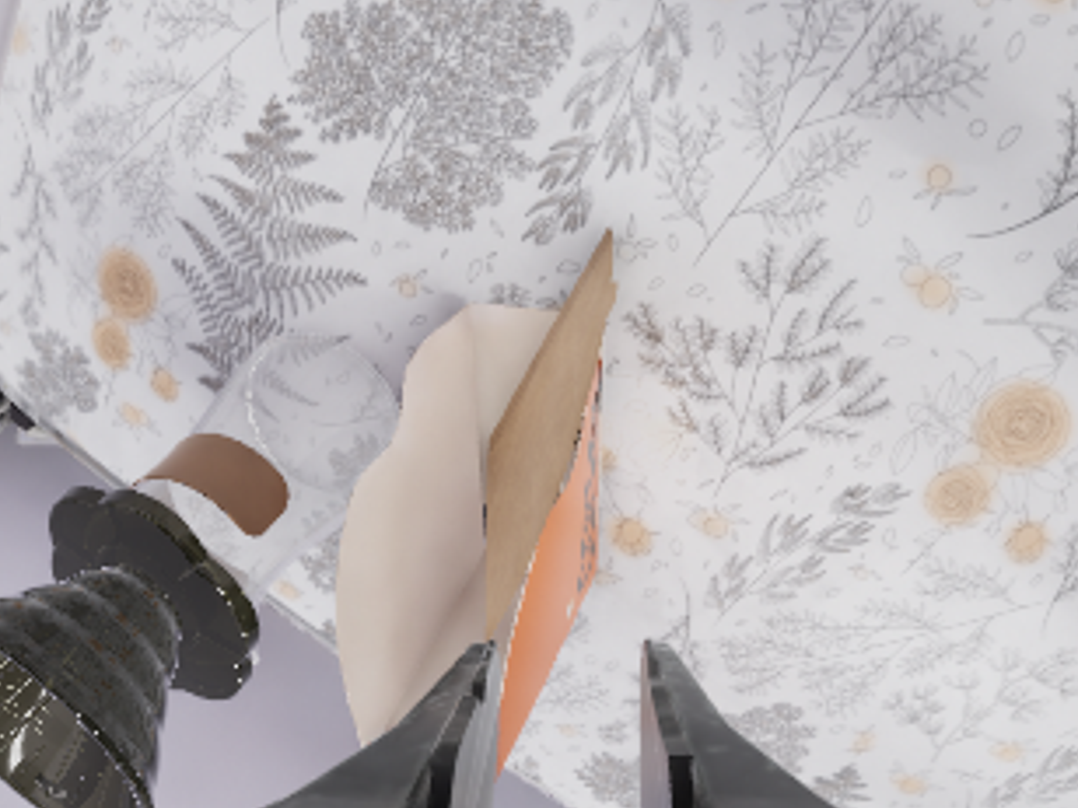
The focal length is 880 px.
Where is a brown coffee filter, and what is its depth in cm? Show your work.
Position in the image: (526, 477)
Edge pixels: (486, 578), (598, 241)
Span in pixels = √((598 - 486)² + (578 - 241)²) = 355 px
Physical span ≈ 13.0 cm
Distance from the camera = focal length × physical span / span in pixels = 880 × 13.0 / 355 = 32.2 cm
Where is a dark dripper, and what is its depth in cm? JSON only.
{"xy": [64, 729], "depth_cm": 28.1}
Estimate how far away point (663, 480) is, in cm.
36.9
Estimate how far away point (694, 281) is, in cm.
31.2
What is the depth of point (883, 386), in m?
0.316
